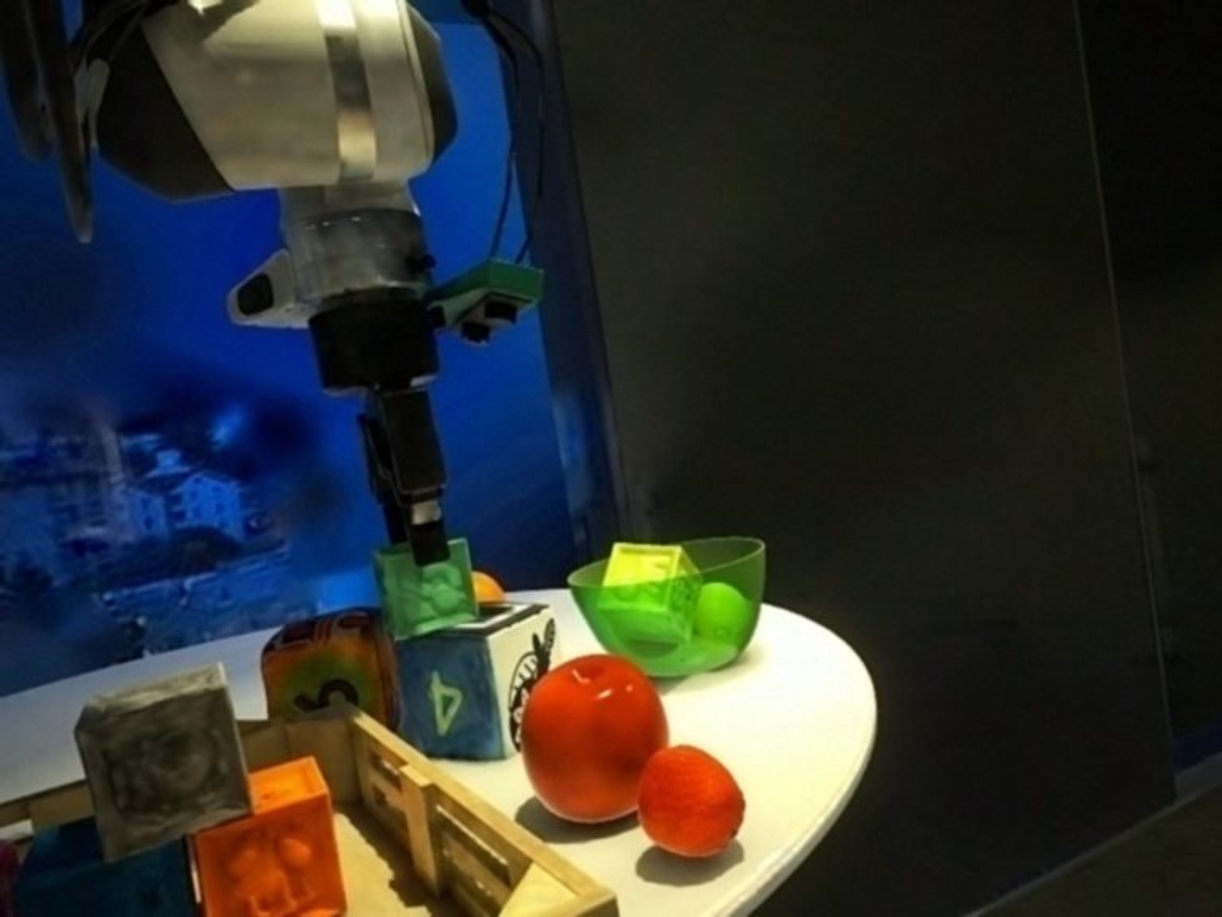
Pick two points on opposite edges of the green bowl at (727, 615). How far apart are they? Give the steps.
Actual span: about 12.8 cm
Opposite edges: (587, 624), (762, 595)
Span in the image = sqrt((762 - 587)^2 + (624 - 595)^2) = 177 px
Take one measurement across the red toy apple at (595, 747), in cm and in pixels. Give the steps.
Actual span: about 7.9 cm
Opposite edges: (595, 654), (595, 821)
Span in the image = 821 - 654 = 167 px
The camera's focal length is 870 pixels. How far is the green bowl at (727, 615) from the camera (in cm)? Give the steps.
Depth = focal length * actual span / span in the image = 870 * 12.8 / 177 = 62.9 cm
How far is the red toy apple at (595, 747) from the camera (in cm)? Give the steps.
Depth = focal length * actual span / span in the image = 870 * 7.9 / 167 = 41.2 cm
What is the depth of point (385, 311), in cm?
51.9
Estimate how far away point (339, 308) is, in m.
0.514
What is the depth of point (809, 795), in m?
0.413
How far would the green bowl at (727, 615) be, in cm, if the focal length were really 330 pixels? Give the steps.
Depth = focal length * actual span / span in the image = 330 * 12.8 / 177 = 23.9 cm
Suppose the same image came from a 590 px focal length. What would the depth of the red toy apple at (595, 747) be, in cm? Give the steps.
Depth = focal length * actual span / span in the image = 590 * 7.9 / 167 = 27.9 cm
